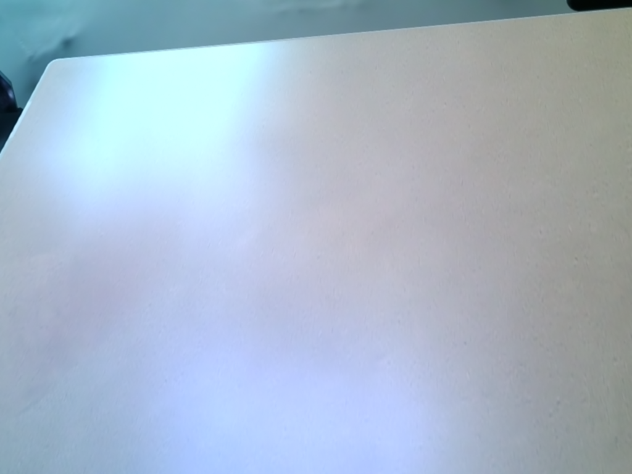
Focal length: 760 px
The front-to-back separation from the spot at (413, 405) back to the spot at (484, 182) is 4.5 inches.
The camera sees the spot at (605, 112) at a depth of 22.6 inches.
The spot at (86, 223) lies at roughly 22.7 inches from the camera.
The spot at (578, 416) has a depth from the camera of 16.1 inches.
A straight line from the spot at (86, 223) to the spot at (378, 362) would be 10.2 inches long.
